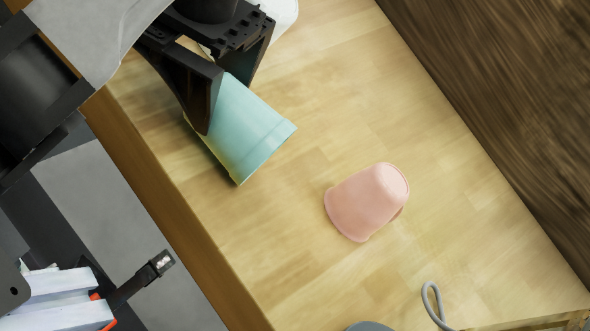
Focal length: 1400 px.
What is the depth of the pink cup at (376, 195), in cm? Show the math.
Actual size ≈ 8.2 cm
Endpoints: (332, 223), (405, 178)
Apparent size = √((405 − 332)² + (223 − 178)²) = 86 px
Distance = focal length × actual size / apparent size = 1400 × 8.2 / 86 = 133.5 cm
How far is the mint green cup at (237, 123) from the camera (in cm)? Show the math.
Actual size ≈ 6.4 cm
Endpoints: (211, 150), (261, 99)
Apparent size = √((261 − 211)² + (150 − 99)²) = 71 px
Distance = focal length × actual size / apparent size = 1400 × 6.4 / 71 = 126.2 cm
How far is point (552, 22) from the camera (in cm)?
156.5
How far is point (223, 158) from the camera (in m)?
1.24
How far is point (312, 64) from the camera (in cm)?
148.2
